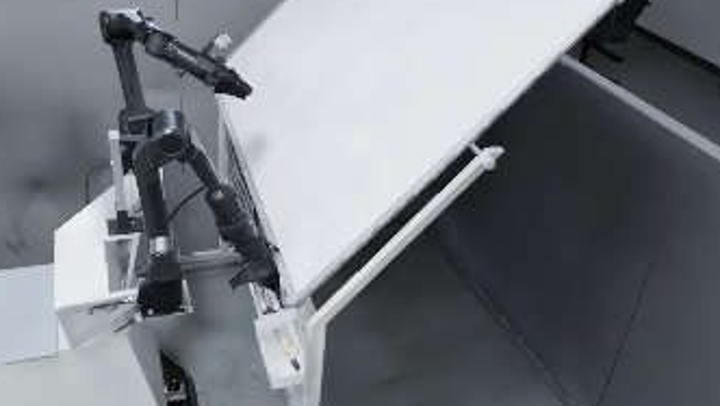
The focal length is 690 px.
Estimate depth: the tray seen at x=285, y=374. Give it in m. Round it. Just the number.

1.6

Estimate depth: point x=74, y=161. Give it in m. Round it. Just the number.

2.5

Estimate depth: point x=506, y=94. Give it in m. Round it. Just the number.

1.3

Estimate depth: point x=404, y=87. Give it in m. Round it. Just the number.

1.6

